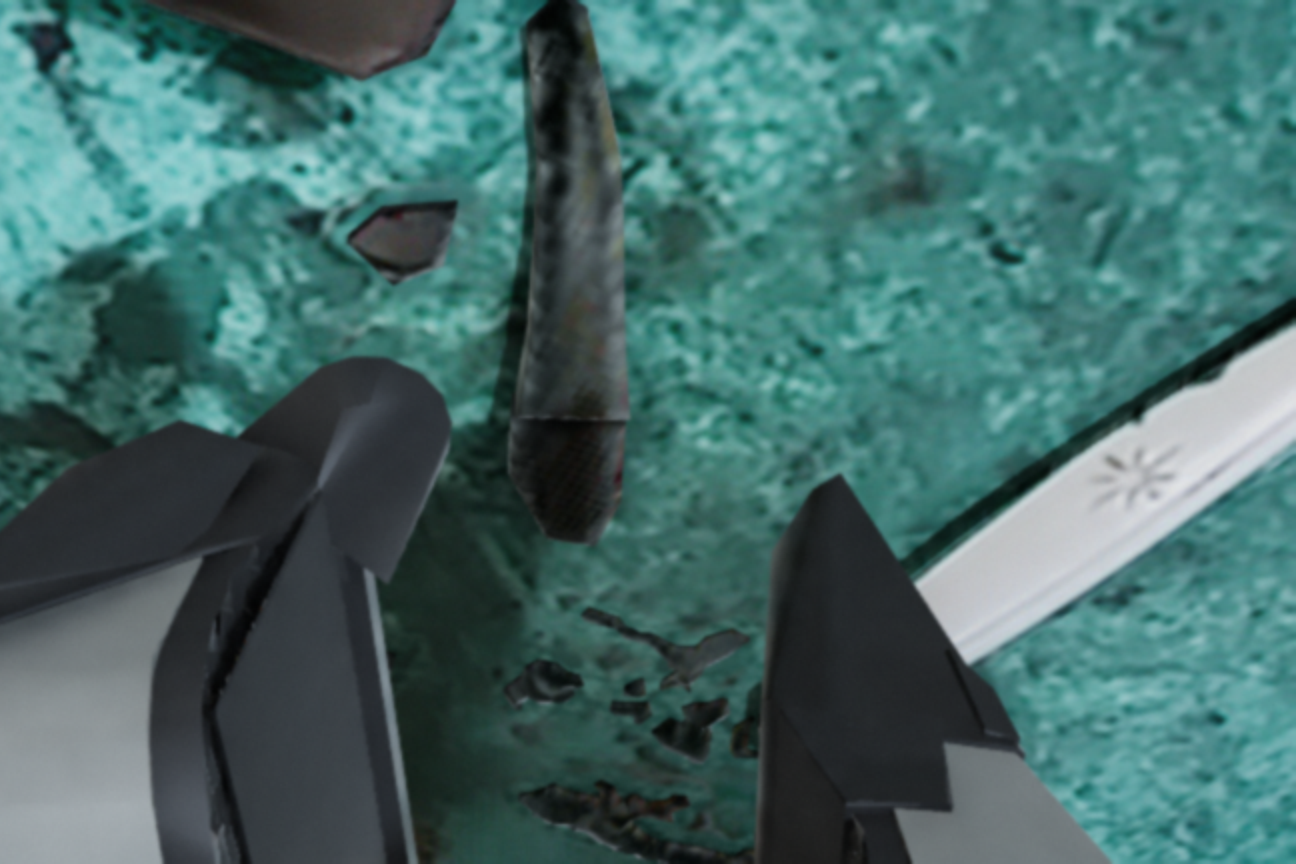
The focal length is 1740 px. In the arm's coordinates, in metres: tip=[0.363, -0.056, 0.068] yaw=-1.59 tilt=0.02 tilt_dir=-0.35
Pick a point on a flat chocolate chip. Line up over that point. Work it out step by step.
Flat chocolate chip: pixel (419, 245)
Going straight down, the gripper lands at: (592, 353)
Gap right in the picture ~ -0.015 m
Gap up in the picture ~ 0.011 m
Picture right, in the arm's axes = (cos(yaw), sin(yaw)) = (cos(-1.59), sin(-1.59)) = (-0.019, -1.000)
Picture up, in the arm's axes = (-sin(yaw), cos(yaw)) = (1.000, -0.019)
Move = gap right * picture right + gap up * picture up = -0.015 * (-0.019, -1.000) + 0.011 * (1.000, -0.019) = (0.011, 0.015) m
Target = tip + move = (0.363, -0.056) + (0.011, 0.015) = (0.374, -0.041) m
Distance to move = sqrt(0.011**2 + 0.015**2) = 0.019 m
Lined up to begin with (within 0.02 m)? 0.019 < 0.02, so yes
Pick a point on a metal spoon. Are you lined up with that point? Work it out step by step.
Metal spoon: pixel (1023, 567)
Going straight down, the gripper lands at: (592, 353)
Gap right in the picture ~ 0.041 m
Gap up in the picture ~ -0.029 m
Picture right, in the arm's axes = (cos(yaw), sin(yaw)) = (cos(-1.59), sin(-1.59)) = (-0.019, -1.000)
Picture up, in the arm's axes = (-sin(yaw), cos(yaw)) = (1.000, -0.019)
Move = gap right * picture right + gap up * picture up = 0.041 * (-0.019, -1.000) + (-0.029) * (1.000, -0.019) = (-0.030, -0.040) m
Target = tip + move = (0.363, -0.056) + (-0.030, -0.040) = (0.333, -0.096) m
Distance to move = sqrt((-0.030)**2 + (-0.040)**2) = 0.050 m
Lined up (within 0.02 m)? 0.050 >= 0.02, so no
